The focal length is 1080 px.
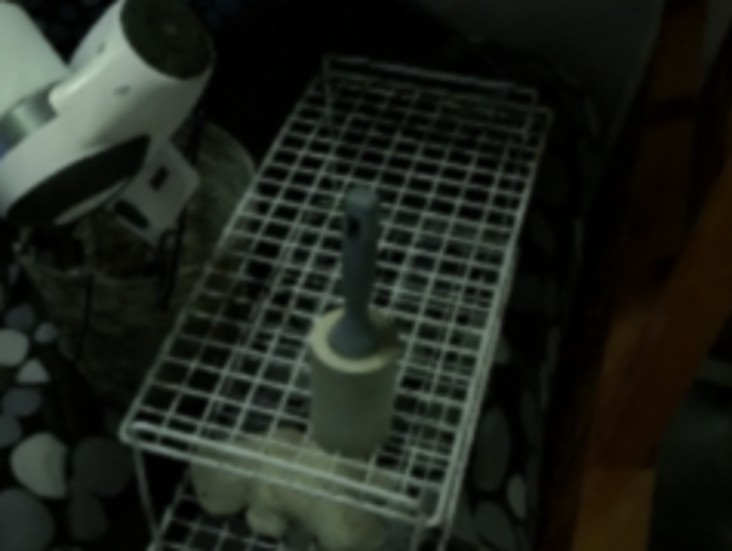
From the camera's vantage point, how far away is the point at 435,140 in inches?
63.32

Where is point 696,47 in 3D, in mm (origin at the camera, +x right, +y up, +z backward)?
(491, 340, -1731)

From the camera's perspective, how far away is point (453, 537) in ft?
3.78

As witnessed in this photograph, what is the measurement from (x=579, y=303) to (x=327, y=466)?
1.18 m

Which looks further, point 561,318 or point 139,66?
point 561,318

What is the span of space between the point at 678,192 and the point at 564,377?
0.52 meters

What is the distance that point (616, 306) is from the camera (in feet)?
4.22

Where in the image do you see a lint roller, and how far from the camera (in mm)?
(352, 386), 757 mm

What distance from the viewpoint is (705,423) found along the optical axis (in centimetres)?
243.0

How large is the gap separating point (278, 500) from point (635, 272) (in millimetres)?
590

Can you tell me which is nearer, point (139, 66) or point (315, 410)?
point (139, 66)

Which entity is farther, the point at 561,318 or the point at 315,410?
the point at 561,318

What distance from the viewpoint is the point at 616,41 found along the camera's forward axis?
2.05 metres

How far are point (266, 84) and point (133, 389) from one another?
53.3 centimetres

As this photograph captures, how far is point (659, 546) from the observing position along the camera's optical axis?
217.8 cm

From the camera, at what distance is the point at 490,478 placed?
1.33 m

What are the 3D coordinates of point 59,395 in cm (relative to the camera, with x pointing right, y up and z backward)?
(-35.9, -14.1, -123.9)

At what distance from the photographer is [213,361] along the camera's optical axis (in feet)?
4.01
